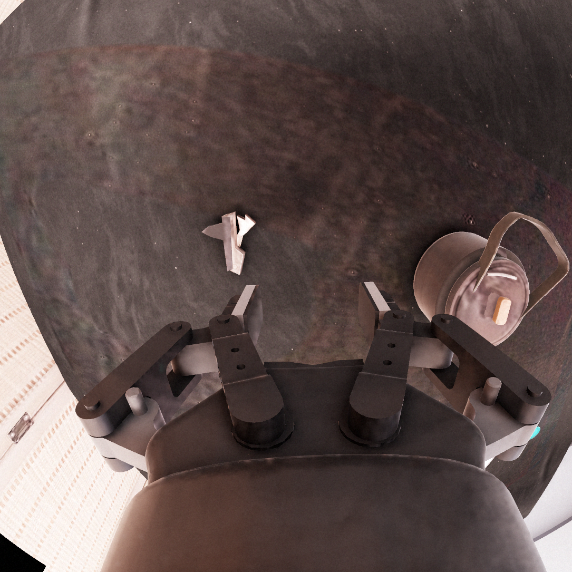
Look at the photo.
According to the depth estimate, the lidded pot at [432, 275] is 22 centimeters from the camera.
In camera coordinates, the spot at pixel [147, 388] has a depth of 9 centimeters.
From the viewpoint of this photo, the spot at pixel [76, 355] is 32 centimeters away.
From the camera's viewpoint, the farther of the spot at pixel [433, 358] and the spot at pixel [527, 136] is the spot at pixel [527, 136].
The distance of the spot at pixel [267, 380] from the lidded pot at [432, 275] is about 19 centimeters.
